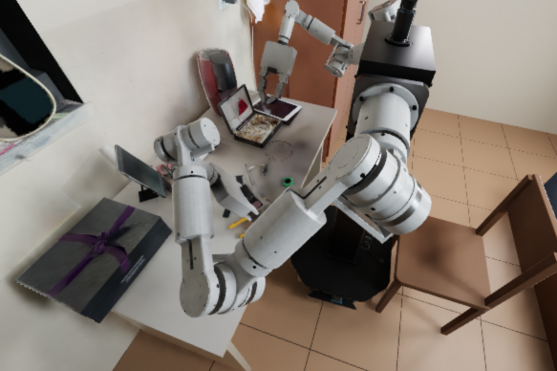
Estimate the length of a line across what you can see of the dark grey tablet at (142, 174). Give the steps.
True span ~ 20.5 cm
Edges: (115, 156), (164, 189)
Span in the image = sqrt((164 - 115)**2 + (189 - 156)**2) = 59 px
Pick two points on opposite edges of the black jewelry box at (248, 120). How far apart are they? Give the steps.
True span ~ 27.2 cm
Edges: (225, 97), (269, 141)
Span in the image = sqrt((269 - 225)**2 + (141 - 97)**2) = 62 px
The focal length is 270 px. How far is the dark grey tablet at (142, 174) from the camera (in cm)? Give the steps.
Distance from the camera = focal length * true span / span in the image = 270 * 20.5 / 59 = 93.8 cm
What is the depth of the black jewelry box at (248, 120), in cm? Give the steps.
Distance from the camera = focal length * true span / span in the image = 270 * 27.2 / 62 = 118.5 cm
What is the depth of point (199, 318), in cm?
75.9
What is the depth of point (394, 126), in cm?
51.0
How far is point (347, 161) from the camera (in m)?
0.442
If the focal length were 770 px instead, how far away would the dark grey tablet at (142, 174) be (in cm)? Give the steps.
Distance from the camera = focal length * true span / span in the image = 770 * 20.5 / 59 = 267.5 cm
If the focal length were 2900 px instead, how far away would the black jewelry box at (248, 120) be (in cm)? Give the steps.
Distance from the camera = focal length * true span / span in the image = 2900 * 27.2 / 62 = 1272.3 cm
